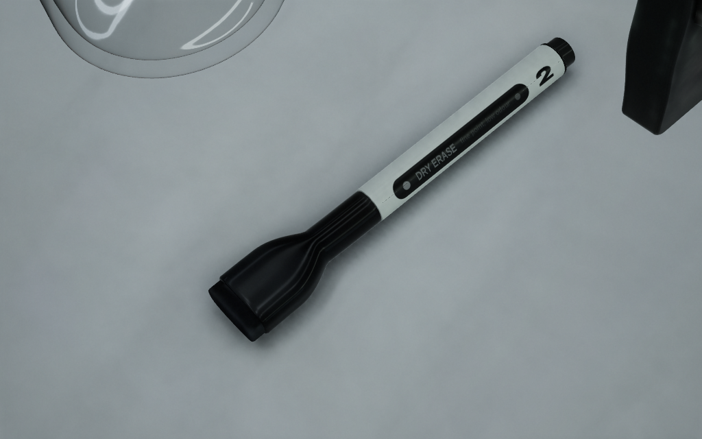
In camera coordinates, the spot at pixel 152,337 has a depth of 11 inches.
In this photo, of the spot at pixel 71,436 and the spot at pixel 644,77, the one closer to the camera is the spot at pixel 644,77.
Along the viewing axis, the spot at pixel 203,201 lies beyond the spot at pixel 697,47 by 6 inches.
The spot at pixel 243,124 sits 12 inches from the camera.
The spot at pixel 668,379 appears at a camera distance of 10 inches.
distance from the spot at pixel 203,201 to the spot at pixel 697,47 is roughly 7 inches
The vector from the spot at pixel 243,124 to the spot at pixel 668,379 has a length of 5 inches.
